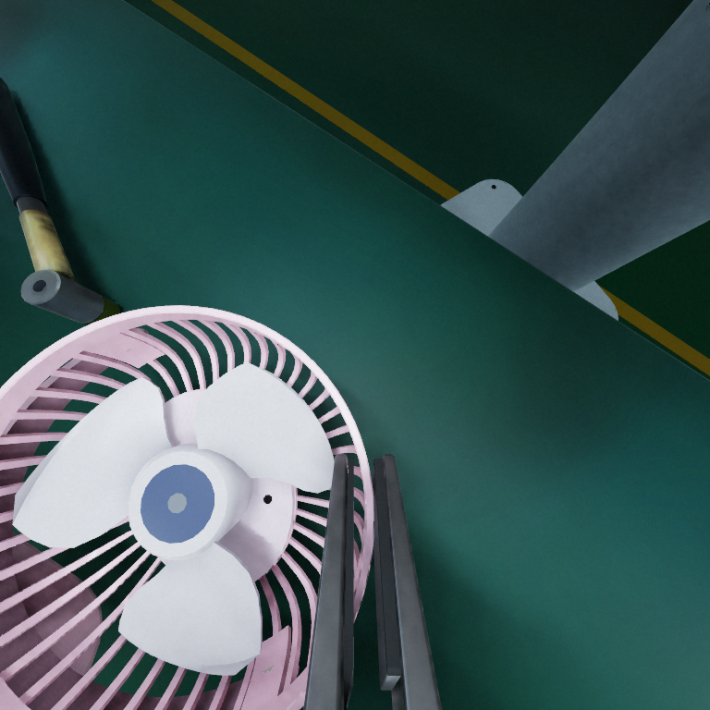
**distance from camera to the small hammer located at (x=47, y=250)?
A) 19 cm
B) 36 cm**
A

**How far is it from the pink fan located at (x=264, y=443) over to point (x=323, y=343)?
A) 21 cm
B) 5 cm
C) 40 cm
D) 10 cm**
D

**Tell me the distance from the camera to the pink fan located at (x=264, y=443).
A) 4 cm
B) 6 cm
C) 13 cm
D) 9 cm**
C

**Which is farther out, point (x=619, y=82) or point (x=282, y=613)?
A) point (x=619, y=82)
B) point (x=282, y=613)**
A

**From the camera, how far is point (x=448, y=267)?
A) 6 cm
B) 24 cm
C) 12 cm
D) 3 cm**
B

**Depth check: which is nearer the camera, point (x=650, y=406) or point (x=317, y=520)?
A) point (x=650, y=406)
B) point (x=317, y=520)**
B

